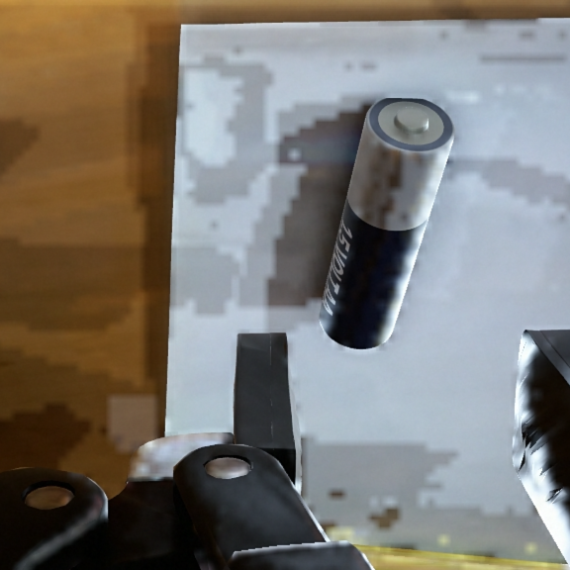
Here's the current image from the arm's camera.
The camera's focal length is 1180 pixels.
**Question:** Is the point at x=233, y=44 located on the left relative to the gripper in this image? Return a boolean.
**Answer:** true

**Question:** Would the gripper still be short of the point at x=390, y=89 after advancing 6 cm in the direction it points? Return a boolean.
**Answer:** false

**Question:** How big is the gap between the gripper tips and the thick battery at x=397, y=151 in cm?
**Answer:** 3.9 cm

**Question:** The point at x=233, y=44: still ahead of the fingertips after they advance 4 cm in the direction they face? Return a boolean.
**Answer:** false

**Question:** Seen from my wrist camera, is the point at x=233, y=44 above or below my line, and how far in cm?
**Answer:** up: 4.5 cm

**Question:** Looking at the wrist feed, should the fingers be moved up or down to point at the point at x=390, y=89?
**Answer:** up

